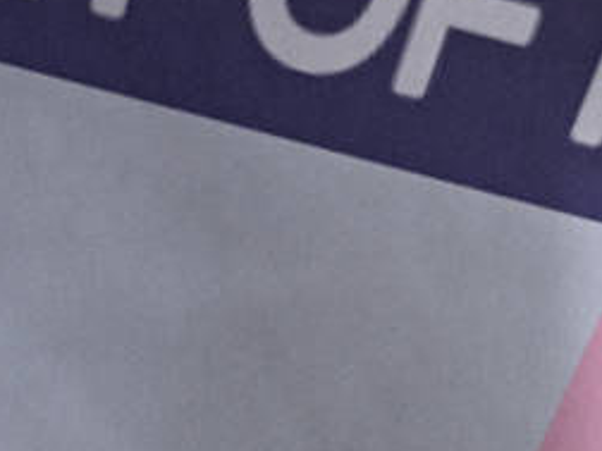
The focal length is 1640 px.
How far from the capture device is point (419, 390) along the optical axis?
3.55 inches

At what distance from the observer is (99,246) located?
8.6 cm

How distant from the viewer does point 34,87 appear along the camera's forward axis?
8.2 cm

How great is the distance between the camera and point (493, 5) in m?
0.079

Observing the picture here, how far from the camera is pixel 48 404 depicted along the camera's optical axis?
0.300 ft

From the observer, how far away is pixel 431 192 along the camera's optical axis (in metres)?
0.084

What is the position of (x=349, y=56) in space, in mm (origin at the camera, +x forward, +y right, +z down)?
(81, 2, -8)

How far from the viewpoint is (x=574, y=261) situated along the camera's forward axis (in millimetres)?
86

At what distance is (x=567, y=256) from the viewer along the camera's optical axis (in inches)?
3.38

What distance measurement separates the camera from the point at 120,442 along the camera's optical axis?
0.092 meters

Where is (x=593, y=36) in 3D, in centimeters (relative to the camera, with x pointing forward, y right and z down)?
(8.0, 1.4, -0.9)

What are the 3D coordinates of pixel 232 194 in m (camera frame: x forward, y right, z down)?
(0.085, -0.004, -0.002)
